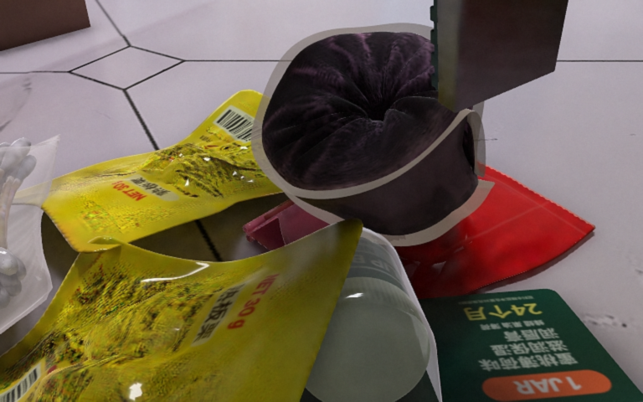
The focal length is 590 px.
* **distance camera to point 268,8 (mm):** 408
* **camera range to the yellow snack packet at pixel 219,169 (mm):** 210
* **closer one (point 6,9, point 95,347):** point 95,347
* **estimated 3D distance, the yellow snack packet at pixel 219,169 to point 268,8 (mm):** 232
* **point 566,213 depth (mm):** 207
* **camera range to point 337,180 (mm):** 138
* **Distance (point 481,246, point 6,9) (mm):** 309
